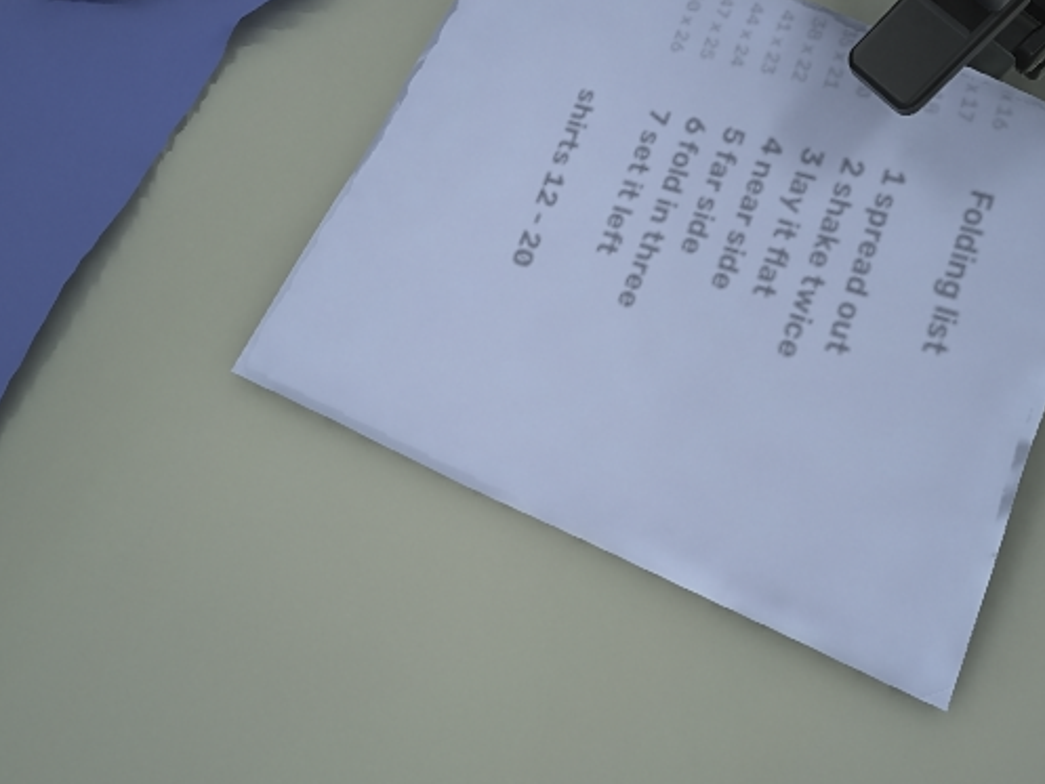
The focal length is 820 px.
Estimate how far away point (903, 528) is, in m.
0.202
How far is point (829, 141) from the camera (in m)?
0.232
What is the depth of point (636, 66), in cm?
24.8
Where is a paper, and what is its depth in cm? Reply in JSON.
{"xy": [787, 343], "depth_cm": 22.0}
